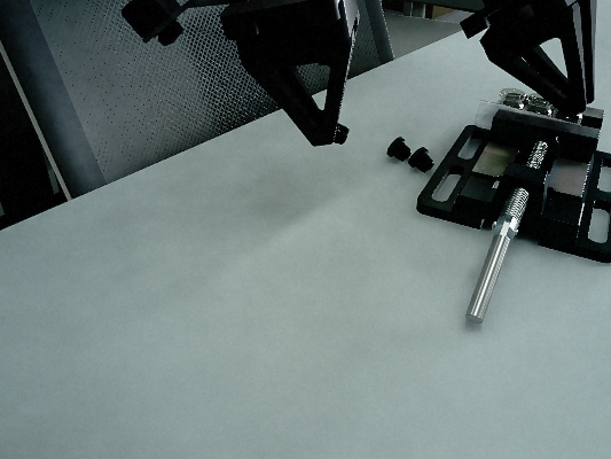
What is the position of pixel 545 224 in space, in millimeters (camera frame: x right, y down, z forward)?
(156, -3, 384)

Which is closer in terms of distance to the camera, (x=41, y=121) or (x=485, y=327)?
(x=485, y=327)

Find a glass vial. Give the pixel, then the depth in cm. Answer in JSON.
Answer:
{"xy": [509, 94], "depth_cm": 47.5}

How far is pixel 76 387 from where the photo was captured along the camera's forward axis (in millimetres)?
295

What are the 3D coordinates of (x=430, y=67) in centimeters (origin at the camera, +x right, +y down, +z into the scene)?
(14.2, -18.4, 67.4)

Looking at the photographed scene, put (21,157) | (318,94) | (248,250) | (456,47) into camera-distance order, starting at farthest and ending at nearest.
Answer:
(21,157) > (456,47) > (318,94) > (248,250)

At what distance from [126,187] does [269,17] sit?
0.192m

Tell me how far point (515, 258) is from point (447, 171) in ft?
0.343

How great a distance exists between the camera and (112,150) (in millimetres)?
472

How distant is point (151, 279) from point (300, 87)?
0.520 feet

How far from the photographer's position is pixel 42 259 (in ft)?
1.238

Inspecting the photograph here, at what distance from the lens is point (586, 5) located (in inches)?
16.74

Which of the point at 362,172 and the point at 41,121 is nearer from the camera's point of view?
the point at 41,121

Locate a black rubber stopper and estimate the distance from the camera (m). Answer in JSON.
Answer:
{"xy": [420, 156], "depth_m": 0.467}

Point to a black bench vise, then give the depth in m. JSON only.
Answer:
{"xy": [507, 188], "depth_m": 0.384}

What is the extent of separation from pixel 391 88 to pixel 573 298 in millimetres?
334

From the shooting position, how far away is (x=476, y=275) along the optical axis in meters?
0.368

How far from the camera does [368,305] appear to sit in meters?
0.345

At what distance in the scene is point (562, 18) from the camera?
398 millimetres

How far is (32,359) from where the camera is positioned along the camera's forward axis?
1.015ft
